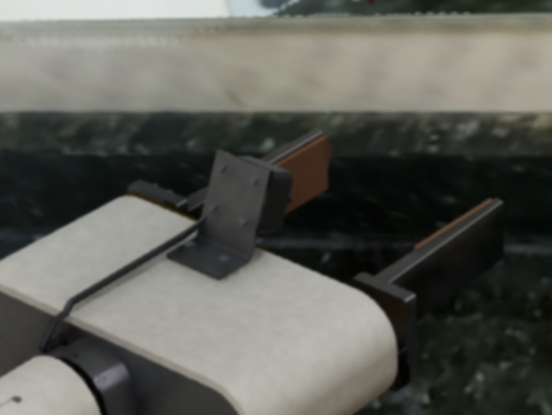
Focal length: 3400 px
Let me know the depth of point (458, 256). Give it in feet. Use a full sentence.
The range from the camera to point (458, 256) is 4.3ft.
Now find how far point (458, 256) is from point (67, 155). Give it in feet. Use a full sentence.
A straight line from point (67, 155) to point (458, 256) would be 0.9ft long.
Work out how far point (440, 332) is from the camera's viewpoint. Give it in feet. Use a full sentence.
From the viewpoint of this photo, point (440, 332) is 4.9ft away.
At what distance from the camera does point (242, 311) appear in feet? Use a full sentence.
Point (242, 311) appears at a camera distance of 4.1ft.
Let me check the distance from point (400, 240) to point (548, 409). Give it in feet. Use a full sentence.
The straight-line distance between point (400, 240) and point (548, 409) is 0.4ft.
